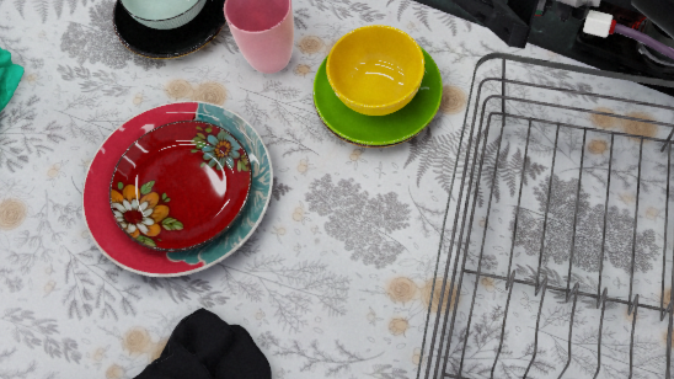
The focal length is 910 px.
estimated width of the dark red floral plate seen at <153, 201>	162 mm
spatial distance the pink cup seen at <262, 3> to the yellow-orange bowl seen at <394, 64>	174 mm
